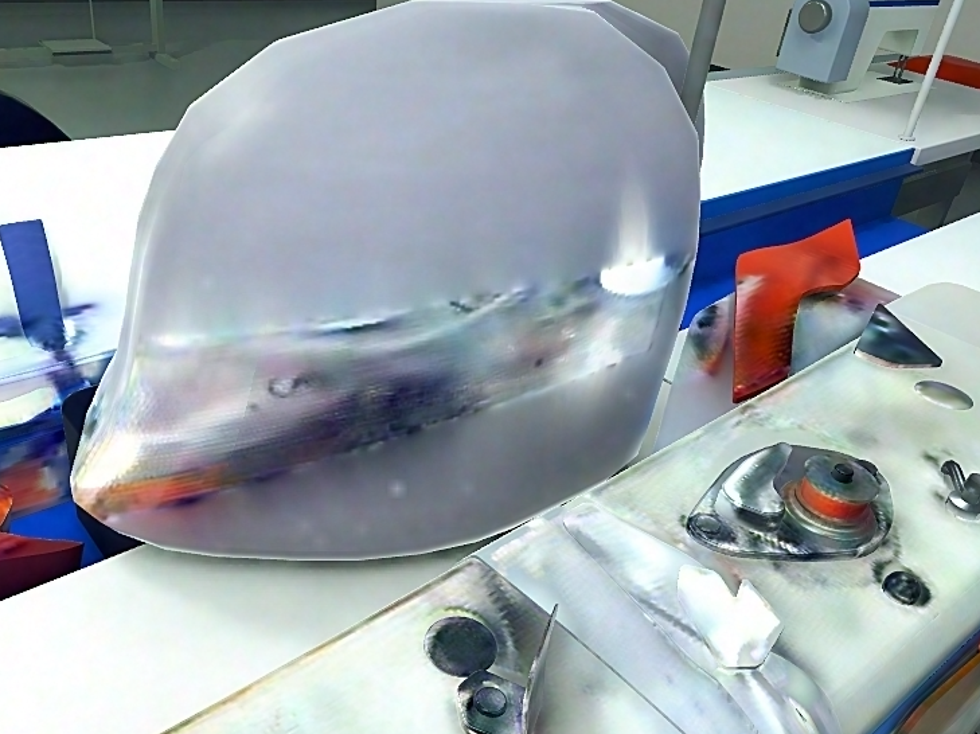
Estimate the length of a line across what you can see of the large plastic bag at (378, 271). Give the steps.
True size ≈ 33.5 cm
Endpoints: (139, 209), (673, 349)
Apparent size = sqrt((673 - 139)^2 + (349 - 209)^2) = 552 px
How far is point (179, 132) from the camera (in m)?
0.525
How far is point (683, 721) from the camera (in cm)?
19.2
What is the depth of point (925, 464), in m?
0.293
